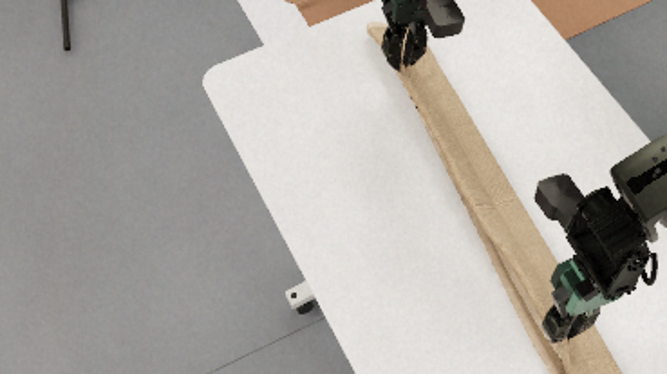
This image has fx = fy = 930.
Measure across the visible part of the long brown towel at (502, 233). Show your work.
Physical span: about 8.6 cm
Opposite edges: (483, 245), (531, 217)
Apparent span = sqrt((531 - 483)^2 + (245 - 217)^2) = 56 px
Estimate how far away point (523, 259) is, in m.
1.37
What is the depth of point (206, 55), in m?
2.69
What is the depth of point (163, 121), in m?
2.57
